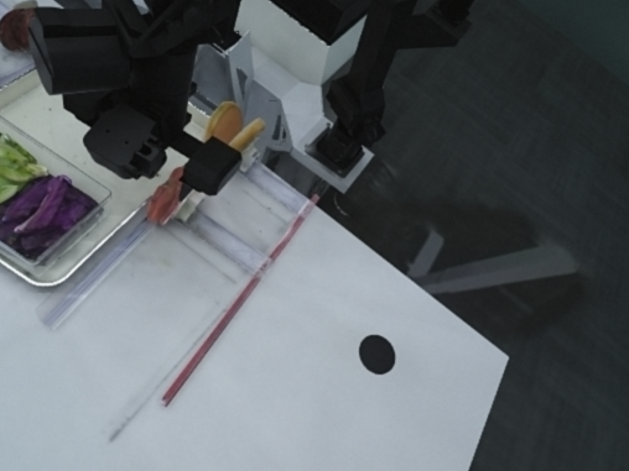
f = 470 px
How far is the clear plastic holder at (223, 240) from me, looking through this camera (centimeters)?
Answer: 69.0
Estimate the camera's range to the point at (303, 276). Answer in centimeters.
Answer: 71.2
Roughly how much farther back than the lettuce leaf at (15, 174) is the point at (448, 14) (centimeters)?
Answer: 54.9
For the point at (175, 157) and the point at (289, 443), how much farther from the camera is the first (centimeters)?
Answer: 14.7
How far are the clear plastic holder at (223, 240) and the lettuce leaf at (15, 174) from each other (centimeters)?
Answer: 27.4
Now determine: the point at (469, 357) or the point at (546, 383), which is farther from the camera?
Answer: point at (546, 383)
How far back from the lens is the point at (396, 221) (centimeters)?
Answer: 184.9
Give me the direct distance from the point at (175, 157) to the point at (546, 383). Answer in centimeters.
Answer: 160.6
